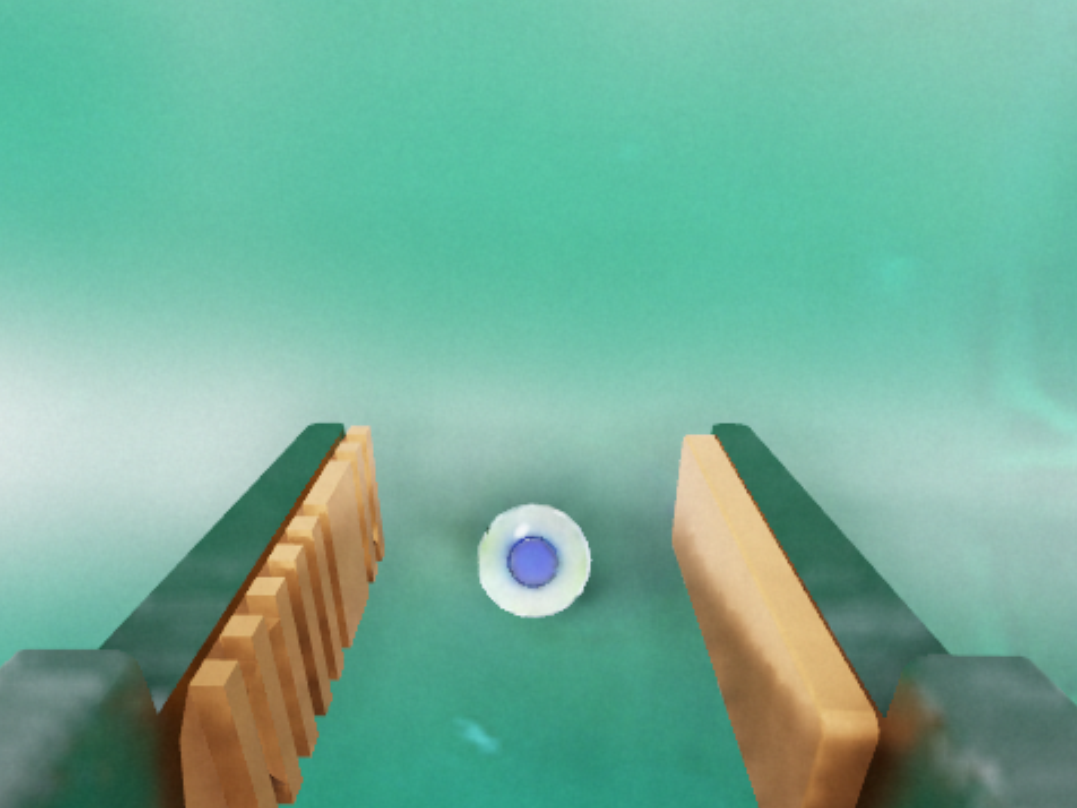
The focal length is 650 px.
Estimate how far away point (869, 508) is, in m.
0.08
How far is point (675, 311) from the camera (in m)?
0.08
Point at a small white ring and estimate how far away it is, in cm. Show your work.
Pixel: (532, 580)
Endpoints: (477, 561), (589, 561)
Span in pixels = 589 - 477 = 112 px
Real span: about 1.4 cm
Distance = focal length * real span / span in pixels = 650 * 1.4 / 112 = 8.1 cm
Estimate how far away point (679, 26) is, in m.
0.08
